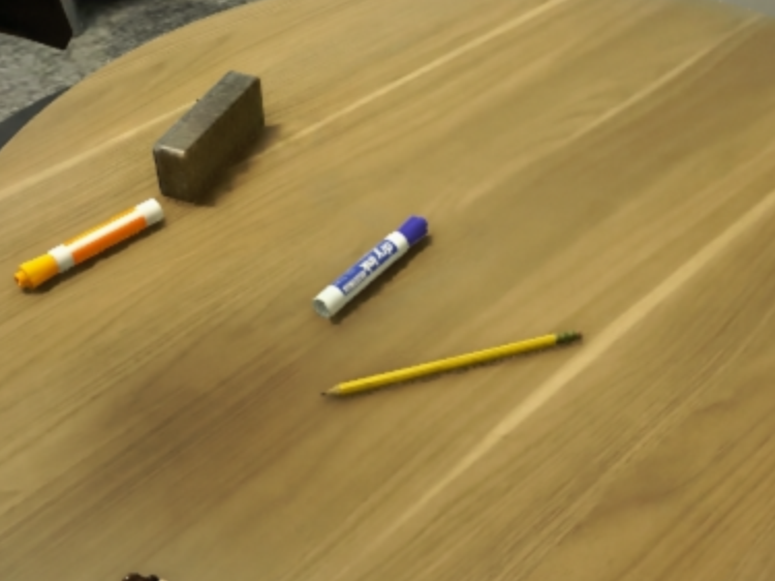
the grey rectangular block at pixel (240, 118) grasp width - 5.6 centimeters
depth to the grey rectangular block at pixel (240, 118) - 87.8 centimeters
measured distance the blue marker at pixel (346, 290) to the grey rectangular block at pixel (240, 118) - 22.0 centimeters
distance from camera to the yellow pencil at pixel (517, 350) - 71.3 centimeters
